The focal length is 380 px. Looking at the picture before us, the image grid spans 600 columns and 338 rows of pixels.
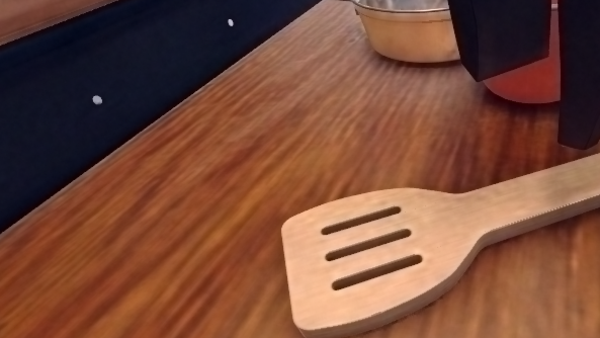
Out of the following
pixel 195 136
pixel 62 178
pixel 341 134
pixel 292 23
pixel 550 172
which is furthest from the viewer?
pixel 62 178

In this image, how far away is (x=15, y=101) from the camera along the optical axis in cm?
36.9

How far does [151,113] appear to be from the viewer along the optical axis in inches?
17.82

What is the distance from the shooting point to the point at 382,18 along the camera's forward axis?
0.648 ft

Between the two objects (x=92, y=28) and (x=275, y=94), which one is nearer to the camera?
(x=275, y=94)

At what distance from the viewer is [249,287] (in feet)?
0.39

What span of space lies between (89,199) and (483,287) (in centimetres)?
15.6

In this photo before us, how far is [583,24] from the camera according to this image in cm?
5.1

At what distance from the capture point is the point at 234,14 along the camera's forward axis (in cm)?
53.7

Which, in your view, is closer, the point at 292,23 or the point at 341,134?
the point at 341,134

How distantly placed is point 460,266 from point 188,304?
0.08 metres

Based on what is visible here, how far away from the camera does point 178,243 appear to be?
5.69 inches

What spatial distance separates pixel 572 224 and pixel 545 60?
2.76 inches

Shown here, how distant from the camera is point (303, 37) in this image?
0.29m

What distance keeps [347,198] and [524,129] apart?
8.0cm

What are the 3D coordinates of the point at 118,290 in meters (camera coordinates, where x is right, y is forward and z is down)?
(-0.048, 0.135, 0.038)

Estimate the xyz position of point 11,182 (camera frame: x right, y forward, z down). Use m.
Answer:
(-0.187, 0.367, 0.016)

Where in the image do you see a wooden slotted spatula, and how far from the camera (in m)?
(422, 234), 0.099 m
